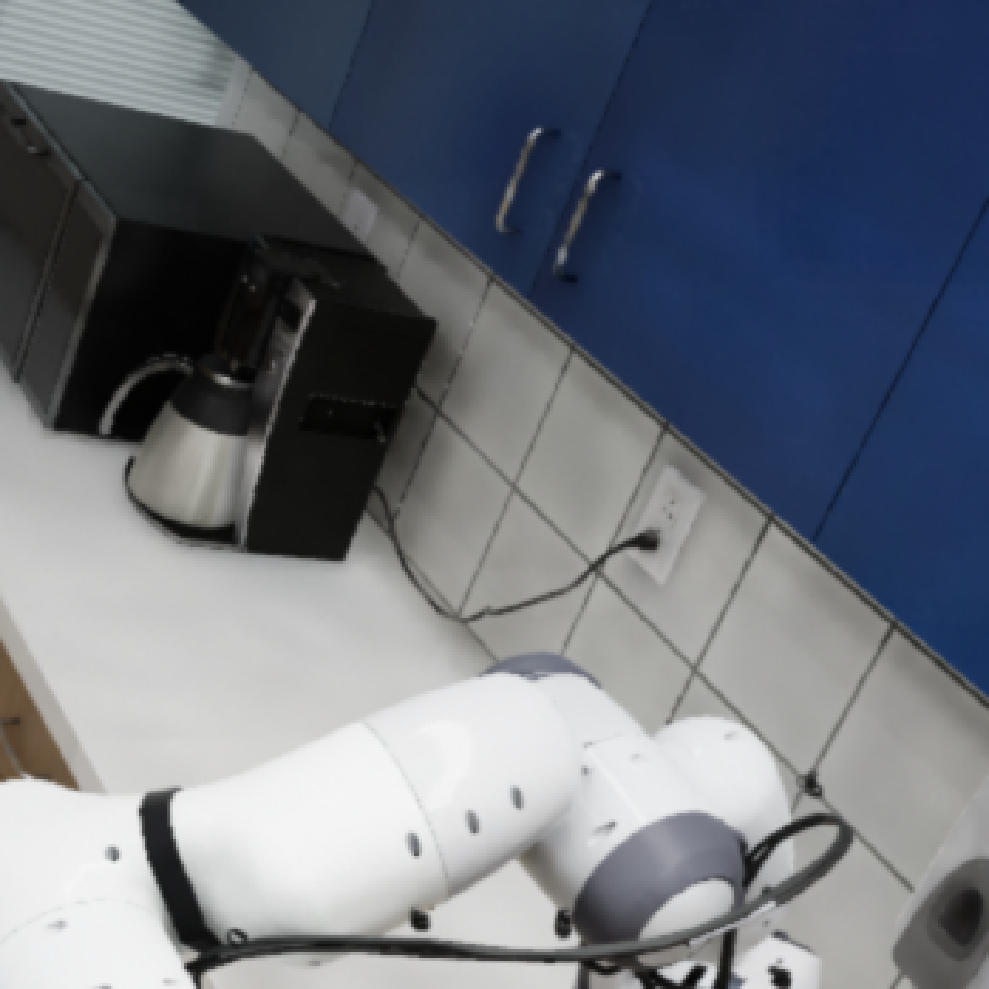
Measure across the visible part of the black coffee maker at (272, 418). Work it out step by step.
Physical span ≈ 41.8 cm
Edge pixels: (221, 549), (339, 249)
Span in pixels = √((339 − 221)² + (549 − 249)²) = 322 px
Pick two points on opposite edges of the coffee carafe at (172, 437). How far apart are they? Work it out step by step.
Physical span ≈ 20.2 cm
Edge pixels: (162, 515), (184, 357)
Span in pixels = √((184 − 162)² + (515 − 357)²) = 160 px
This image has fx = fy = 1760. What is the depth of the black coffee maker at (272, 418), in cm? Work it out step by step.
Depth = focal length × physical span / span in pixels = 1760 × 41.8 / 322 = 228.5 cm
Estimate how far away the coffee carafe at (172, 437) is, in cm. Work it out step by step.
Depth = focal length × physical span / span in pixels = 1760 × 20.2 / 160 = 222.2 cm
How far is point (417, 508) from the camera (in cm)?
242.3
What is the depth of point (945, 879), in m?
1.58
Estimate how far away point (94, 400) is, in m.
2.33
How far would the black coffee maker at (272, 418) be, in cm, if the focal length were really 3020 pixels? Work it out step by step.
Depth = focal length × physical span / span in pixels = 3020 × 41.8 / 322 = 392.0 cm
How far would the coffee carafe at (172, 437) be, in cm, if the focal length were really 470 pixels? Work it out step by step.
Depth = focal length × physical span / span in pixels = 470 × 20.2 / 160 = 59.3 cm
